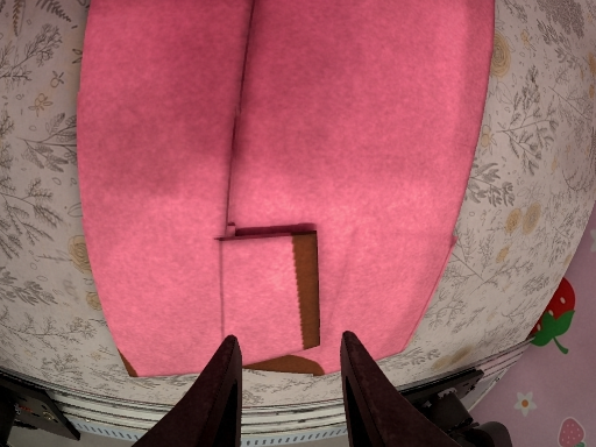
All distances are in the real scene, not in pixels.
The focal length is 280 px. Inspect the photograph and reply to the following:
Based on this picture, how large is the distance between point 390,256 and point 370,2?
161mm

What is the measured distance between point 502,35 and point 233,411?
28.2 centimetres

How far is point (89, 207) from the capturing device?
0.407 feet

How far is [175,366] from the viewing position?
0.186 metres

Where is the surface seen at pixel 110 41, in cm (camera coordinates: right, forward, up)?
(-9.2, 9.3, 8.9)

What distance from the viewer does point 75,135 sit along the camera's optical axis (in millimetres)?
114

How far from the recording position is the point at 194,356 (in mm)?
185

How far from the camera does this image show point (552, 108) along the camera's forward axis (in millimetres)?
177

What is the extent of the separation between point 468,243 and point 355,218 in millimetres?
125

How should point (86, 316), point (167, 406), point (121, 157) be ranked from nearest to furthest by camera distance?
1. point (121, 157)
2. point (86, 316)
3. point (167, 406)

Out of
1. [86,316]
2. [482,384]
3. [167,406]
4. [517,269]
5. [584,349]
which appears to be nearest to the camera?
[86,316]

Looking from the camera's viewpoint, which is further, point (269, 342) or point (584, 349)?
point (584, 349)

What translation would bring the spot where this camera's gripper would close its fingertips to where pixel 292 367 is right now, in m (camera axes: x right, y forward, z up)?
(-0.002, 0.124, -0.079)

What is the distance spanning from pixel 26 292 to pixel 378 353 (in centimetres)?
31.2

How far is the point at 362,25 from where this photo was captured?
0.120 meters

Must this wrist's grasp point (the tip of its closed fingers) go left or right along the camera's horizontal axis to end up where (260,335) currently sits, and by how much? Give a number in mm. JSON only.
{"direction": "left", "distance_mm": 25}

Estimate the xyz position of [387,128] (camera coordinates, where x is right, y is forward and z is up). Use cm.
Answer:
(5.1, 14.9, 5.5)

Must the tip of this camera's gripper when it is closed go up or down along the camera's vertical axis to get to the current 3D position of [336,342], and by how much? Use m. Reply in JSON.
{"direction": "down", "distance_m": 0.052}

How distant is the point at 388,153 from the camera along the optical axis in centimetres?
15.5

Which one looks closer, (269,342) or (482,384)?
(269,342)

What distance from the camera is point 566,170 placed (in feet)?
0.714

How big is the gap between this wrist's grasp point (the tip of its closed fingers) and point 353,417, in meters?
0.034

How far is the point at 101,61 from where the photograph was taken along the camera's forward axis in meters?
0.096

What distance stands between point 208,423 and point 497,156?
9.77 inches

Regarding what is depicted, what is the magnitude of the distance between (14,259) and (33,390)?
0.631ft

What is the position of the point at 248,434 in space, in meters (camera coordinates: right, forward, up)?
(-0.062, 0.277, -0.266)

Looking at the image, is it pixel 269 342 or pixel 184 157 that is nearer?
pixel 184 157
